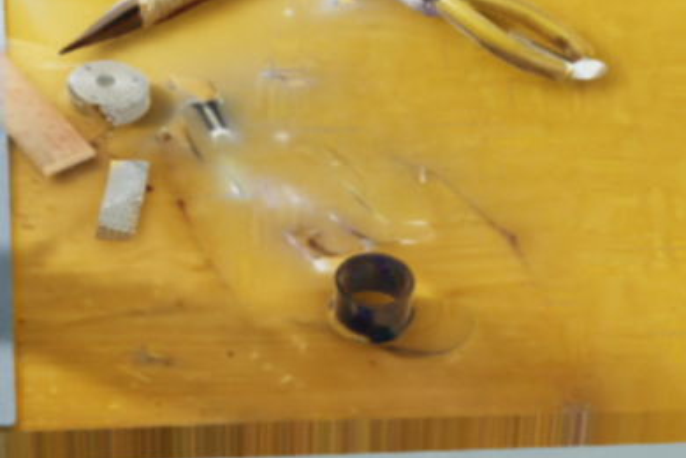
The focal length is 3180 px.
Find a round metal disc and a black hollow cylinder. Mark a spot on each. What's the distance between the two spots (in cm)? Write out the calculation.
Round metal disc: at (116, 87), depth ≈ 131.2 cm
Black hollow cylinder: at (370, 277), depth ≈ 123.9 cm
Offset across the image ≈ 13.3 cm
Depth offset = 131.2 − 123.9 = 7.3 cm
Straight-line distance = √(offset across the image² + depth offset²) = √(13.3² + 7.3²) = 15.2 cm
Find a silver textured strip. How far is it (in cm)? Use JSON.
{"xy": [120, 203], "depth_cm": 126.9}
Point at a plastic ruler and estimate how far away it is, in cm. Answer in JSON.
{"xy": [20, 96], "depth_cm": 131.0}
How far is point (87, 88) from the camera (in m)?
1.31
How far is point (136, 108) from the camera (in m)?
1.31
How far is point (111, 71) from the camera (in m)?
1.32
